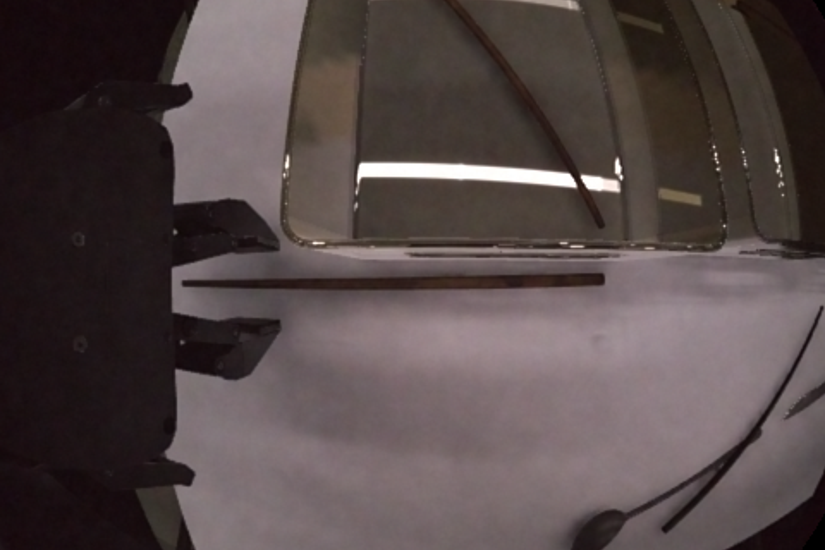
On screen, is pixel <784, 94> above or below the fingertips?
above
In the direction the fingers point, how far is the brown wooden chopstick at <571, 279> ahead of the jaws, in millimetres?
9 mm
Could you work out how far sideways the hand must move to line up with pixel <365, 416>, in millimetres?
53 mm to the right
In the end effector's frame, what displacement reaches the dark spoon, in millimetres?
200 mm to the right, 164 mm down and 12 mm forward
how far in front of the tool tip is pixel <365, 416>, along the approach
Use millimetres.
16 mm
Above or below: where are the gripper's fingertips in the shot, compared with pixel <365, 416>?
above
